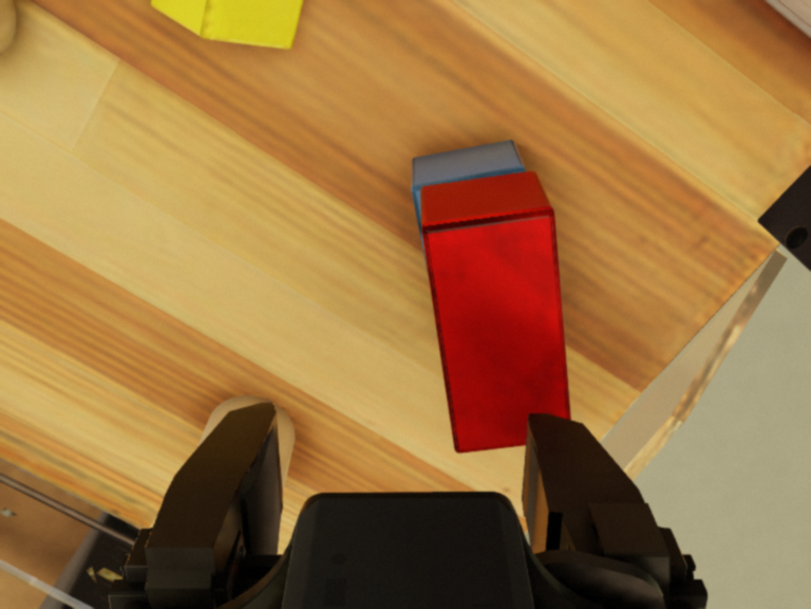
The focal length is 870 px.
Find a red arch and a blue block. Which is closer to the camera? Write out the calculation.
Red arch: pixel (504, 242), depth ≈ 19.1 cm
Blue block: pixel (491, 164), depth ≈ 22.1 cm
Depths: 19.1 < 22.1
Closer: red arch
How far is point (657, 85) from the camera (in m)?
0.23
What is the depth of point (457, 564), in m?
0.10
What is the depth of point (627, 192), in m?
0.25
